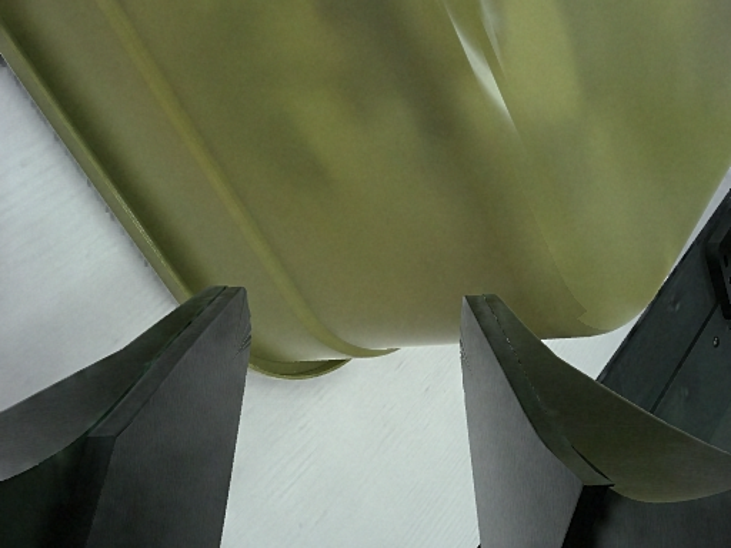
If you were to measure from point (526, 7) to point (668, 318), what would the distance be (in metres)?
0.443

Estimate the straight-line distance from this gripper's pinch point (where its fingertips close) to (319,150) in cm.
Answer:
11.8

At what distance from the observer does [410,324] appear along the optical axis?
0.955 feet

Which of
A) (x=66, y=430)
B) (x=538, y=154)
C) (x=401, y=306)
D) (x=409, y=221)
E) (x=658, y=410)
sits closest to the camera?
(x=66, y=430)

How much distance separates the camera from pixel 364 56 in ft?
0.735

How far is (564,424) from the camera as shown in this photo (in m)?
0.087

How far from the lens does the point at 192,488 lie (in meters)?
0.115

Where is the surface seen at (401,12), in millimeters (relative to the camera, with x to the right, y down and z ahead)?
(9, -63, 210)

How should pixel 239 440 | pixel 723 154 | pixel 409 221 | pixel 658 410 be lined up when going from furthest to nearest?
pixel 658 410
pixel 239 440
pixel 723 154
pixel 409 221

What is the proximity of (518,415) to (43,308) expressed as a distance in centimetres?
23.8

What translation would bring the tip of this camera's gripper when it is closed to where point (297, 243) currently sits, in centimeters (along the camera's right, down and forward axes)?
(-1.8, -1.2, 14.5)

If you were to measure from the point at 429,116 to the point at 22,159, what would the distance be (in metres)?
0.145

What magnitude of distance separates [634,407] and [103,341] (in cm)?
25.1

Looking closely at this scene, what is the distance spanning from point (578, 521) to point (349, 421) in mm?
334

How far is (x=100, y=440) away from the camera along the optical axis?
8.4 cm

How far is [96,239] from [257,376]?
0.299 feet

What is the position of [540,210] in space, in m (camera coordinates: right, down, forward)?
(0.047, -0.017, 0.237)

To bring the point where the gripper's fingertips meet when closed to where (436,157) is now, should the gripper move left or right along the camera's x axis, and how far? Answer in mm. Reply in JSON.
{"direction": "right", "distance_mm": 23}

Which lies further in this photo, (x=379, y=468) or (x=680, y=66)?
(x=379, y=468)

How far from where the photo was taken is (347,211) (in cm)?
26.6

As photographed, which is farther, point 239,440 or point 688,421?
point 688,421

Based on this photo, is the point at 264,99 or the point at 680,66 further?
the point at 680,66

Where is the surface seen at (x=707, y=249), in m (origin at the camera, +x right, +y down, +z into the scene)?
(0.258, -0.019, 0.658)

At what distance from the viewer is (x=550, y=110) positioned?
0.771 feet

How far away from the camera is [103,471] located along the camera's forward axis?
82 millimetres

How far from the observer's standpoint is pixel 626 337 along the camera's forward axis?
0.592 metres

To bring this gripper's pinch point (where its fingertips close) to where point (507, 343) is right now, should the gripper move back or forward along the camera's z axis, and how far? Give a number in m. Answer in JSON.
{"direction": "back", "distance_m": 0.026}
